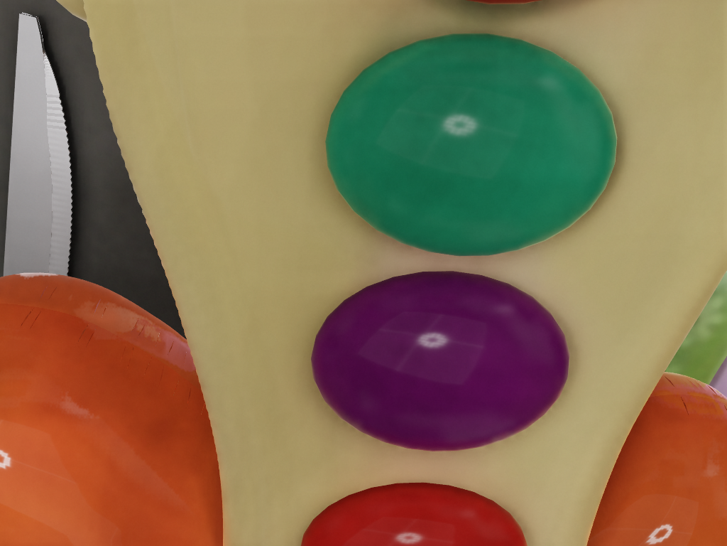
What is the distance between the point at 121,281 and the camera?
0.202m

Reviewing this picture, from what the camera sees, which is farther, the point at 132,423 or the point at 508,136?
the point at 132,423

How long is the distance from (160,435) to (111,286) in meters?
0.143

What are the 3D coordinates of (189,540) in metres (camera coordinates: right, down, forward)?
(-0.014, 0.022, 0.068)

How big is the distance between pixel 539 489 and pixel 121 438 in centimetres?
3.3

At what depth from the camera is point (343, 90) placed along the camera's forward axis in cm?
4.9

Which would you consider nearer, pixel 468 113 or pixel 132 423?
pixel 468 113

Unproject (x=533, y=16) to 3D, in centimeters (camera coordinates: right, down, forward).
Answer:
(1.0, -1.5, 4.7)

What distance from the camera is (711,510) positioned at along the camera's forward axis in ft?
0.236

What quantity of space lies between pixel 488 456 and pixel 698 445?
25 millimetres

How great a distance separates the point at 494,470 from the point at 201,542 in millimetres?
25

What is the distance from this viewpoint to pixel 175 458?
6.8 cm

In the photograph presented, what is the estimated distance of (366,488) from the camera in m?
0.061

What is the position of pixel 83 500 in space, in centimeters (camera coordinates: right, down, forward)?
(-2.2, 1.8, 6.4)

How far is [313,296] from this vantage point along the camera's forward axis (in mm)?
54

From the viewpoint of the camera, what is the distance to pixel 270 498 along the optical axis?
6.2 cm

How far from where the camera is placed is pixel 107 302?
0.240 ft

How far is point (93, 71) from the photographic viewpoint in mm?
179

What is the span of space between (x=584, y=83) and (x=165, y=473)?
4.5 centimetres
